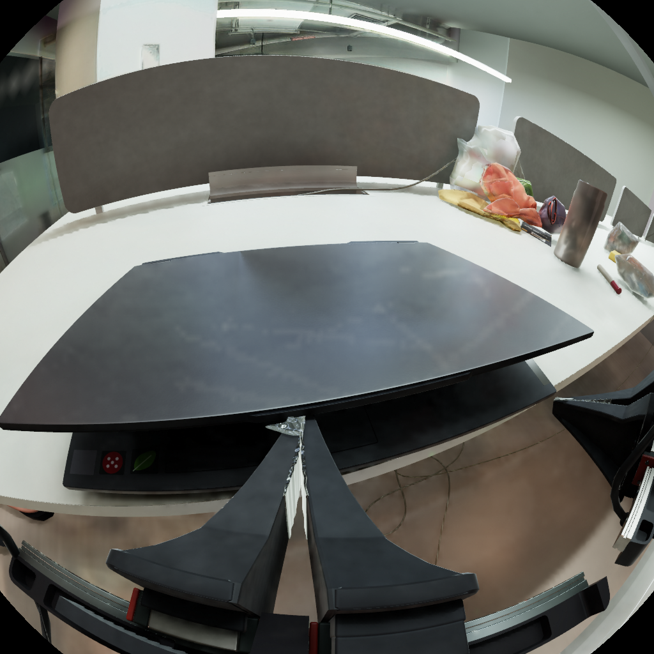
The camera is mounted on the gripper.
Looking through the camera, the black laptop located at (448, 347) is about 12.9cm away.
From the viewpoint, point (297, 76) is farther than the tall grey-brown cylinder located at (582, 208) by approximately 12.1cm.
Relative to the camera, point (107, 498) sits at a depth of 11.9cm.
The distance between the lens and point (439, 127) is 66.2cm.
